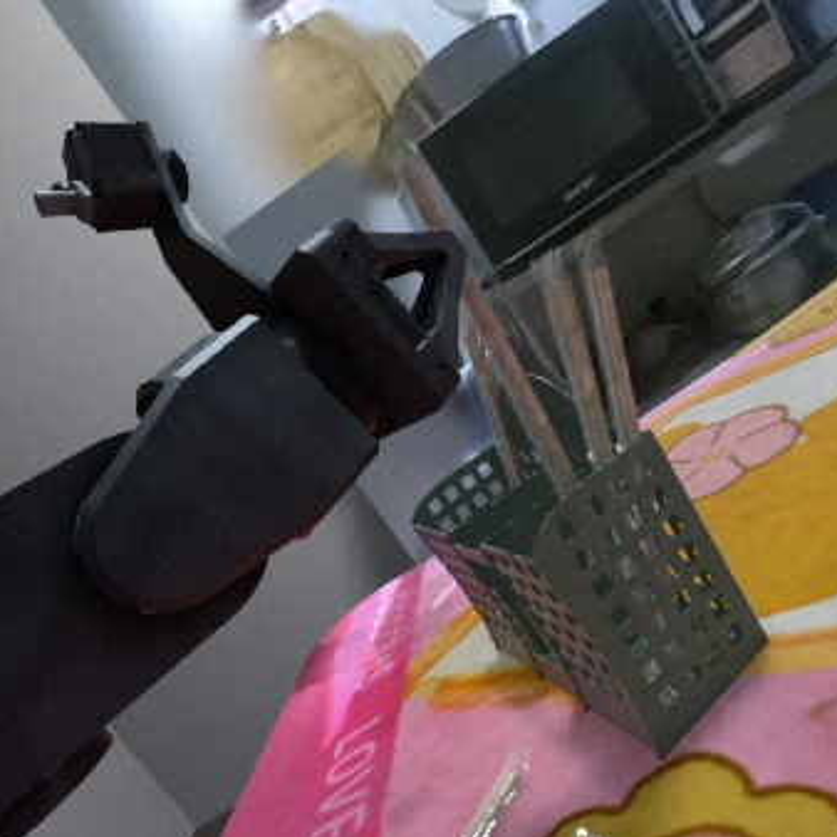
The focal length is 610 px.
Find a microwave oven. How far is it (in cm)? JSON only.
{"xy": [548, 107], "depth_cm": 105.5}
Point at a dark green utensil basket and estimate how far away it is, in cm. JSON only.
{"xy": [595, 654], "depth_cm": 27.6}
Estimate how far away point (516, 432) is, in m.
0.391
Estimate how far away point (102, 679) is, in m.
0.144
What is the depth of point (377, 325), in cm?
18.6
